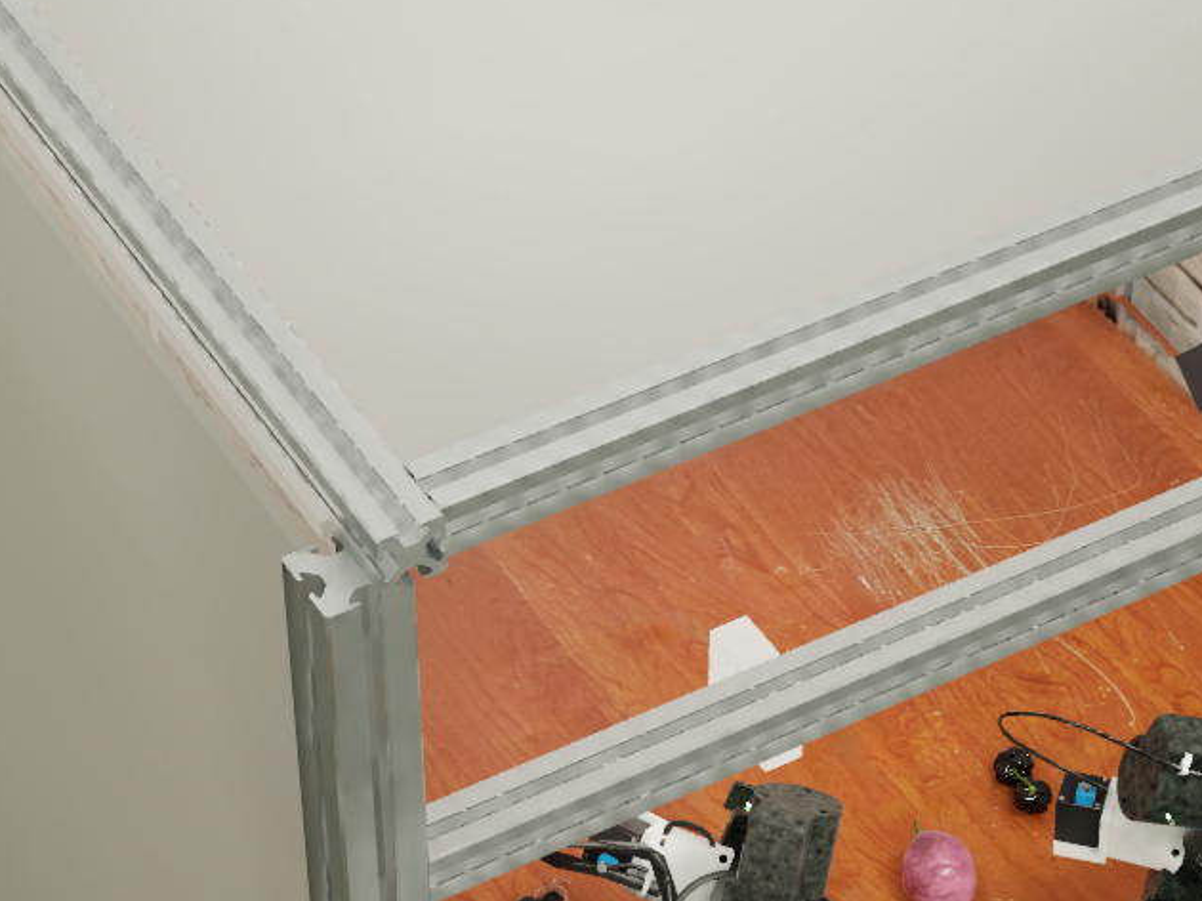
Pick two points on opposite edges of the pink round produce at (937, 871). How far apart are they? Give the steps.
Real span ~ 5.5 cm
Endpoints: (902, 861), (976, 883)
Apparent span = sqrt((976 - 902)**2 + (883 - 861)**2) = 77 px
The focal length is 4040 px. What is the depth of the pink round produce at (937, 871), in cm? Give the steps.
Distance = focal length * real span / apparent span = 4040 * 5.5 / 77 = 288.6 cm
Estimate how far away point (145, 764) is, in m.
1.95
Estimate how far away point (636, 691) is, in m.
3.12
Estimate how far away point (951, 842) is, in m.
2.92
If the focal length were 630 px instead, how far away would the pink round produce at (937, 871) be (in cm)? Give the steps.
Distance = focal length * real span / apparent span = 630 * 5.5 / 77 = 45.0 cm
